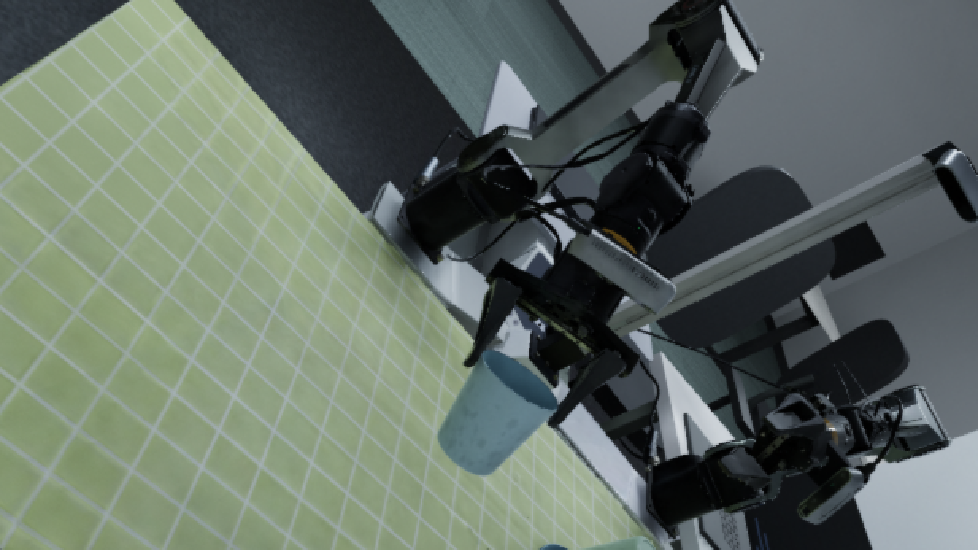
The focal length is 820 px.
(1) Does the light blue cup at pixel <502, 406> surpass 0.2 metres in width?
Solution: no
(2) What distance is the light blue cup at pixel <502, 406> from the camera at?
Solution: ~0.633 metres
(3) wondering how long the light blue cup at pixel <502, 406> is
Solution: ~0.103 metres
